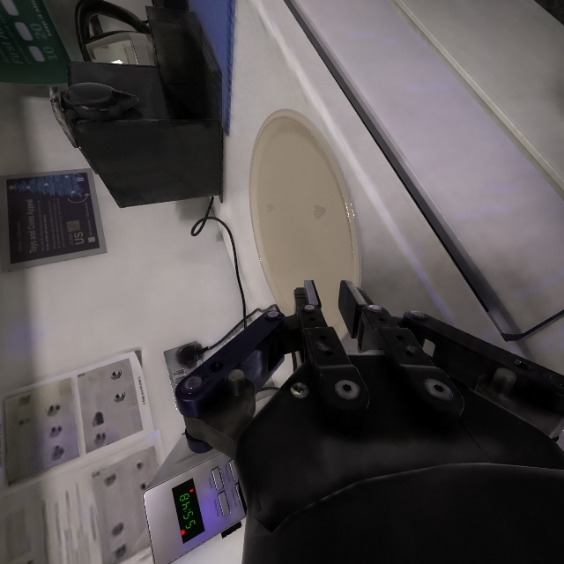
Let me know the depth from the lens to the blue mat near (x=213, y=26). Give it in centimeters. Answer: 36.3 cm
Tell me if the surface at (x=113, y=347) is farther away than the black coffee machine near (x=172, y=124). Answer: Yes
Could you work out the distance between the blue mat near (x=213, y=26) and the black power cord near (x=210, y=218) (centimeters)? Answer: 38.2 cm
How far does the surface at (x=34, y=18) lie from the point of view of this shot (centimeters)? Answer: 64.4 cm
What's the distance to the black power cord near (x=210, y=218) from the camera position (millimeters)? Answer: 669 mm
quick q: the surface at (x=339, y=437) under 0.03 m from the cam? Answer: No
